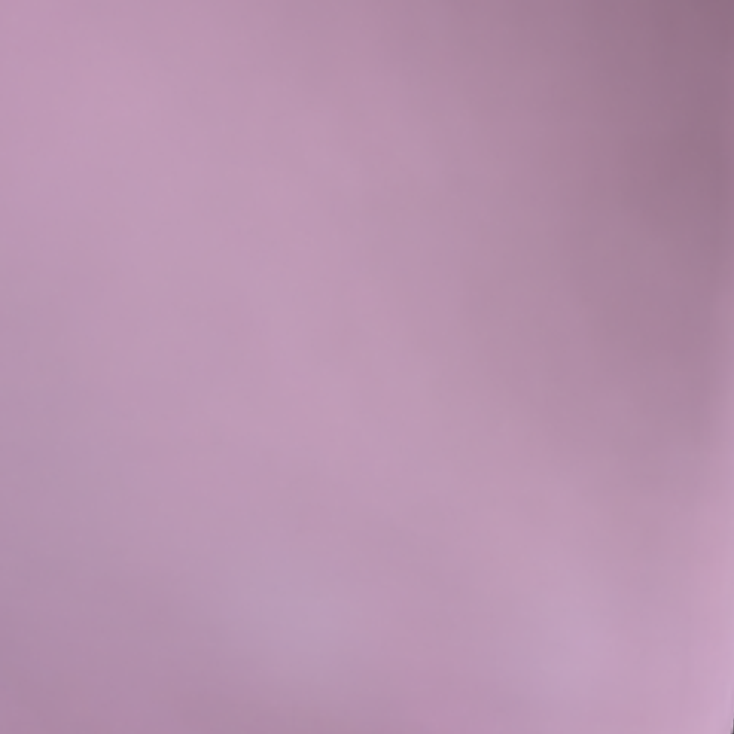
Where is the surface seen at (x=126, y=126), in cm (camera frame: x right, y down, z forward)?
(-6.5, -6.5, 37.8)

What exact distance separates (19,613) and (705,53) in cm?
25.3

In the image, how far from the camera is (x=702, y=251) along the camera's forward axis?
35.9 centimetres

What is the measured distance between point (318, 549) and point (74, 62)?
0.150 meters

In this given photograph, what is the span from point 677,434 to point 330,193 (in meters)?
0.114

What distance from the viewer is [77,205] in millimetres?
385

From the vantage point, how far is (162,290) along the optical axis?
38.6 centimetres

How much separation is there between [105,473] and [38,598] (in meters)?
0.046

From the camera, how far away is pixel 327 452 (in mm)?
389

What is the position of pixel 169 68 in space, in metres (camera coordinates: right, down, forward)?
(-0.053, -0.079, 0.372)

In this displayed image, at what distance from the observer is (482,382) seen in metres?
0.377

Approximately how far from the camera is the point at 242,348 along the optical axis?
386 millimetres

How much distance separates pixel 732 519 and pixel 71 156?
0.680 feet

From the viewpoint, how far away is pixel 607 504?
379mm

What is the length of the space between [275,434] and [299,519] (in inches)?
1.02

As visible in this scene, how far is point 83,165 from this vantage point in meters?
0.382

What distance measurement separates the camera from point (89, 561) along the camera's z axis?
40.9cm

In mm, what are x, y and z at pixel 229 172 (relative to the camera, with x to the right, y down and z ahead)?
(-37, -52, 376)
